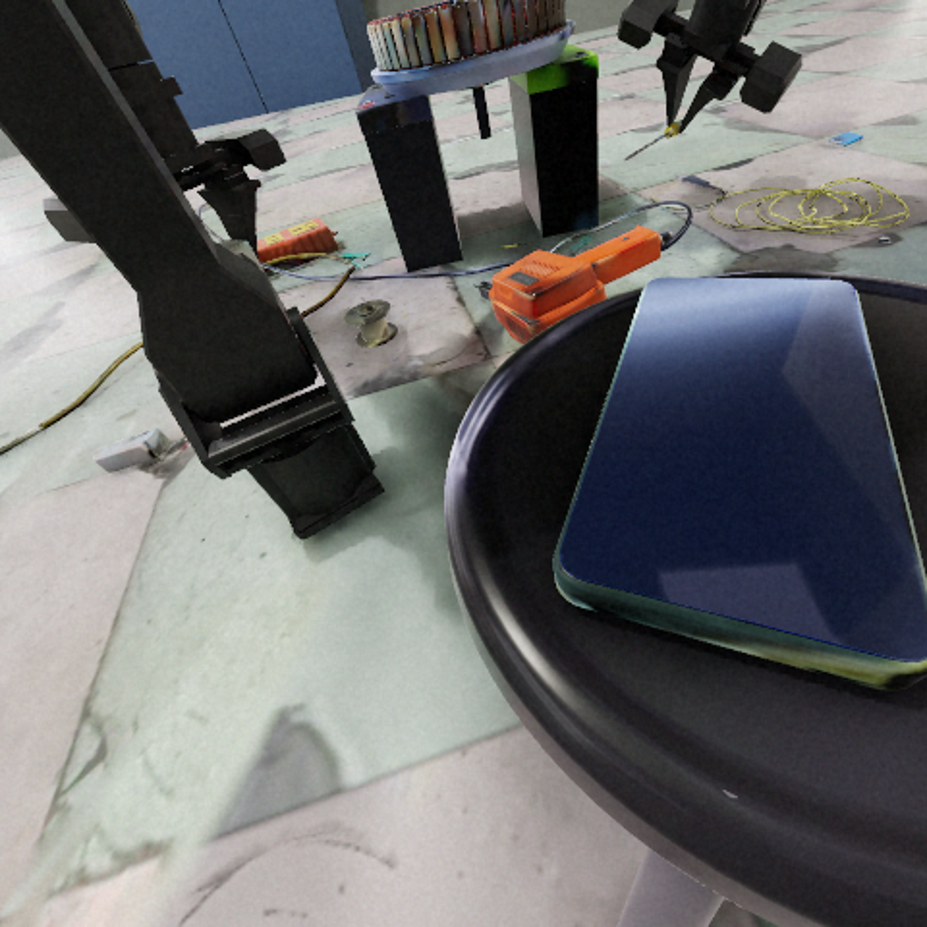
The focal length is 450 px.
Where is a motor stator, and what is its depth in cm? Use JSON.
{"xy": [406, 68], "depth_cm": 45.0}
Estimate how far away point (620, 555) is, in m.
0.114
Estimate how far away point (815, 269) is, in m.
0.439
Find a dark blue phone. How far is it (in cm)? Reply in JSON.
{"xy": [734, 543], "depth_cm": 11.1}
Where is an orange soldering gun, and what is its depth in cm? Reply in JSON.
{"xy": [553, 290], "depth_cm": 35.6}
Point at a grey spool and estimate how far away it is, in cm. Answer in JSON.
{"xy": [371, 323], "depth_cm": 46.1}
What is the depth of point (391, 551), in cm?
29.3
